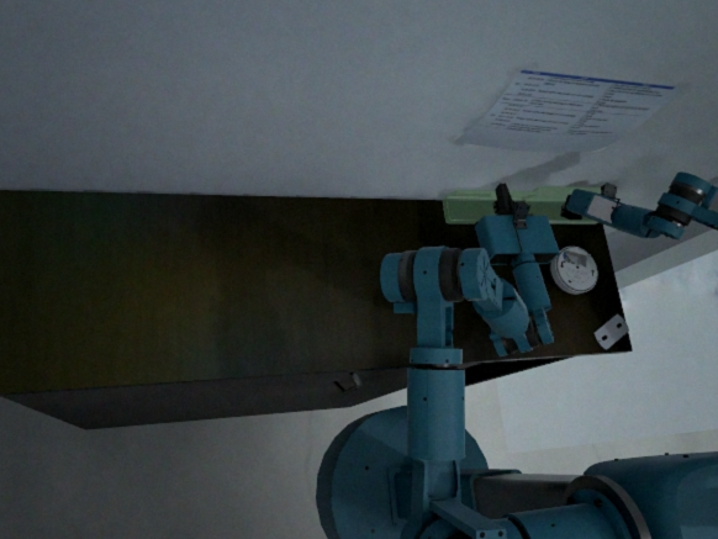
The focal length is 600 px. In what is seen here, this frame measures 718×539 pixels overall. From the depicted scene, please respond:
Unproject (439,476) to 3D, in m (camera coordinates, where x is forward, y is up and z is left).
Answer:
(0.842, -0.288, -0.113)

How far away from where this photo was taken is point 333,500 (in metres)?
1.869

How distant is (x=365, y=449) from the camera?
1943mm

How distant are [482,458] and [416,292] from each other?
4.483 ft

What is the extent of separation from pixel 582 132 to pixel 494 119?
0.180 metres

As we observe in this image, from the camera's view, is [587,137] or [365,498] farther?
[365,498]

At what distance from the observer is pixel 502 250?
1.116 meters

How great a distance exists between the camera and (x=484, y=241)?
1.145 m

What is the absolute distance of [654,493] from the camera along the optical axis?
2.585 feet

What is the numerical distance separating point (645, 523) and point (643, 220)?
50.8 centimetres

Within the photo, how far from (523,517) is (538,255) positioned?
51.3cm

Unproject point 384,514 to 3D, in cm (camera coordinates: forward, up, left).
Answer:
(189.8, -77.0, -8.0)

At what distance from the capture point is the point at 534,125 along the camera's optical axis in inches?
39.06

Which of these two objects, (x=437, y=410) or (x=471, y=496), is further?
(x=471, y=496)

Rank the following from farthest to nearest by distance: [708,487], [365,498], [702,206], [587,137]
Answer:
[365,498] → [587,137] → [702,206] → [708,487]

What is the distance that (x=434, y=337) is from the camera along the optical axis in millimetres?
853

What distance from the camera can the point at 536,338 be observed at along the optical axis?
3.540 feet
